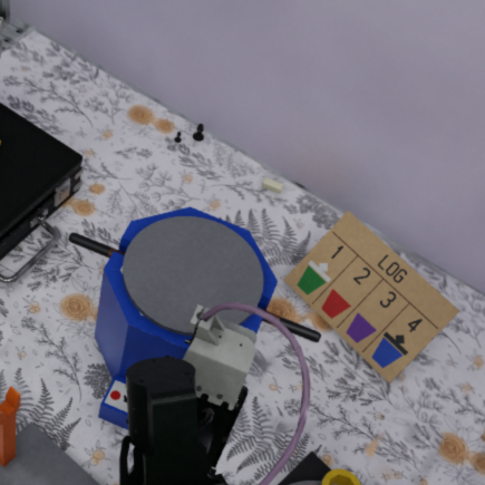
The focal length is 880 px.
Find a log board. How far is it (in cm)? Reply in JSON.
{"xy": [405, 322], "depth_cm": 112.6}
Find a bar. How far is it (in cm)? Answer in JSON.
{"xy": [90, 246], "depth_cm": 101.0}
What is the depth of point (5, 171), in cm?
114.5
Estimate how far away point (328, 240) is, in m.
1.178
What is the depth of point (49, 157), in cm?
117.3
